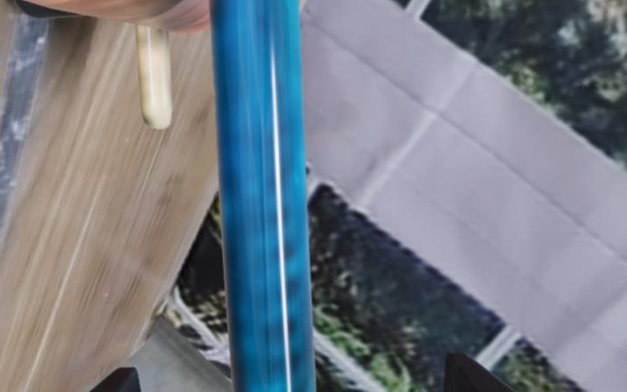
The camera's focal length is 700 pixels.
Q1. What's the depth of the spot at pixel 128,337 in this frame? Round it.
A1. ~0.72 m

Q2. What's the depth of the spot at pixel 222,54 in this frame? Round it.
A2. ~0.11 m

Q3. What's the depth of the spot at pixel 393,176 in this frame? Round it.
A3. ~0.55 m

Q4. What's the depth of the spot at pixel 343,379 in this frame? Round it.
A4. ~0.62 m

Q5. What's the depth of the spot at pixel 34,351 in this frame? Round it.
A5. ~0.57 m

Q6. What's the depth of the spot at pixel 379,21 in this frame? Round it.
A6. ~0.52 m

